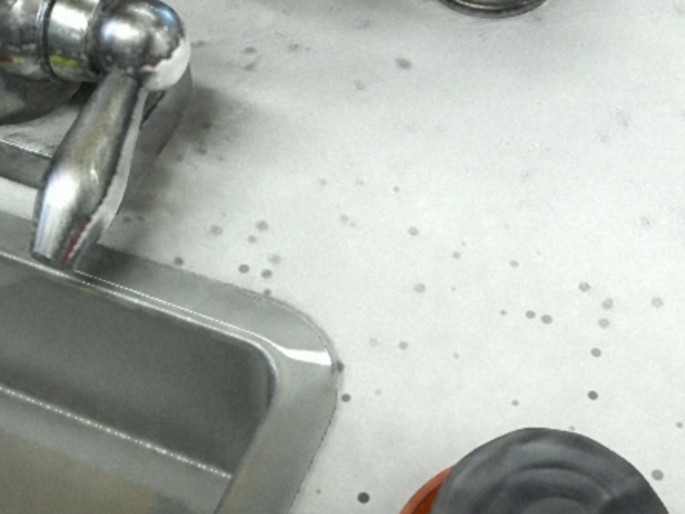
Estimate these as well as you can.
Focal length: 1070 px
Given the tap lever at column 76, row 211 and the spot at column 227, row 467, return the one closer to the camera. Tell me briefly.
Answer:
The nearer one is the tap lever at column 76, row 211.
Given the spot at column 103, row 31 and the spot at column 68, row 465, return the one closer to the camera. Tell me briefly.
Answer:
The nearer one is the spot at column 103, row 31.
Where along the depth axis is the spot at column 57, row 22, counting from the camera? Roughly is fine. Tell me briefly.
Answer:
Close to 28 cm.
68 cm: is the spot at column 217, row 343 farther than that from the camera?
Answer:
No.
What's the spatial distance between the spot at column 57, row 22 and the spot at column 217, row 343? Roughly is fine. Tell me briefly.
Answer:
Around 9 cm, point to point.
